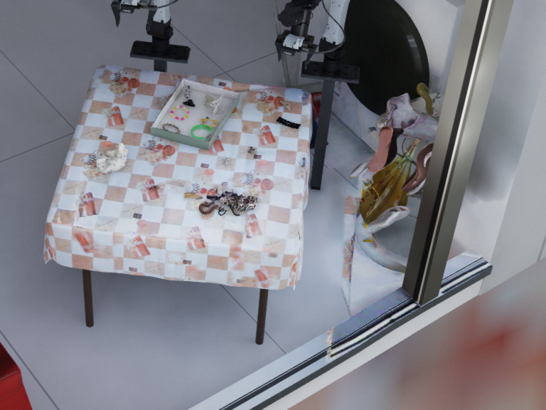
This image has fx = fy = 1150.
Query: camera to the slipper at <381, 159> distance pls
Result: ~3.95 m.
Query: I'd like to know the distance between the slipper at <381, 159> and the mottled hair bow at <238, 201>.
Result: ~0.62 m.
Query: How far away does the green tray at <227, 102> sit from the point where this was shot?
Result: ~3.97 m.
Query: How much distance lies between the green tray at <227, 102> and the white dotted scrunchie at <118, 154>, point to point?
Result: ~0.48 m.
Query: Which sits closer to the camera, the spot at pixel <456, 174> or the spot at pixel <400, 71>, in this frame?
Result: The spot at pixel <456, 174>.
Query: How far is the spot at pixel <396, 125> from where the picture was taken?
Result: ~4.05 m.
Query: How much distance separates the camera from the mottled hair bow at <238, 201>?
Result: ~3.58 m.
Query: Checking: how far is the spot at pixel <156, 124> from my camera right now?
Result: ~3.86 m.
